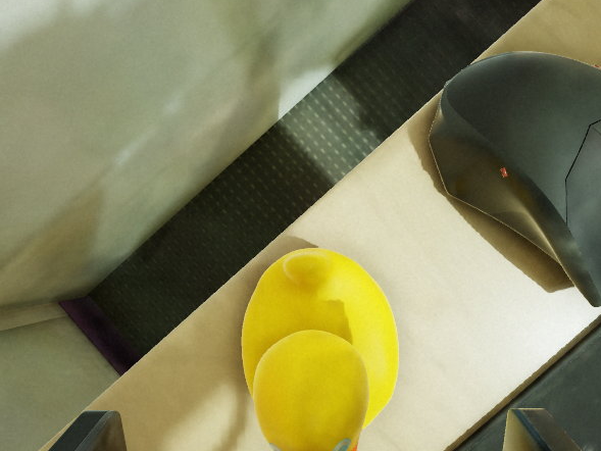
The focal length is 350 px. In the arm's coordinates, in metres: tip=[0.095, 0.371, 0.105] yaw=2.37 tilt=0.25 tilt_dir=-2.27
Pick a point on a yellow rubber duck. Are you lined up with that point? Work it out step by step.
Yellow rubber duck: pixel (339, 366)
Where the gripper would land: (323, 346)
Gap right in the image ≈ 0.006 m
Gap up in the image ≈ 0.010 m, after correcting for the viewing angle (in raw pixels, the point is below the landing spot)
Image right, in the arm's axes = (cos(yaw), sin(yaw)) = (cos(2.37), sin(2.37)) = (-0.717, 0.697)
Image up, in the arm's axes = (-sin(yaw), cos(yaw)) = (-0.697, -0.717)
Move = gap right × image right + gap up × image up = 0.006 × (-0.717, 0.697) + 0.010 × (-0.697, -0.717) = (-0.011, -0.003) m
Goal = tip + move = (0.095, 0.371) + (-0.011, -0.003) = (0.084, 0.368) m
Distance to move = √((-0.011)² + (-0.003)²) = 0.011 m
Lined up (within 0.02 m)? 0.011 < 0.02, so yes
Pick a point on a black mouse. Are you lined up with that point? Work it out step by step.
Black mouse: pixel (511, 160)
Where the gripper would land: (323, 346)
Gap right in the image ≈ 0.066 m
Gap up in the image ≈ 0.073 m
Image right, in the arm's axes = (cos(yaw), sin(yaw)) = (cos(2.37), sin(2.37)) = (-0.717, 0.697)
Image up, in the arm's axes = (-sin(yaw), cos(yaw)) = (-0.697, -0.717)
Move = gap right × image right + gap up × image up = 0.066 × (-0.717, 0.697) + 0.073 × (-0.697, -0.717) = (-0.098, -0.006) m
Goal = tip + move = (0.095, 0.371) + (-0.098, -0.006) = (-0.003, 0.365) m
Distance to move = √((-0.098)² + (-0.006)²) = 0.098 m
Lined up (within 0.02 m)? 0.098 ≥ 0.02, so no
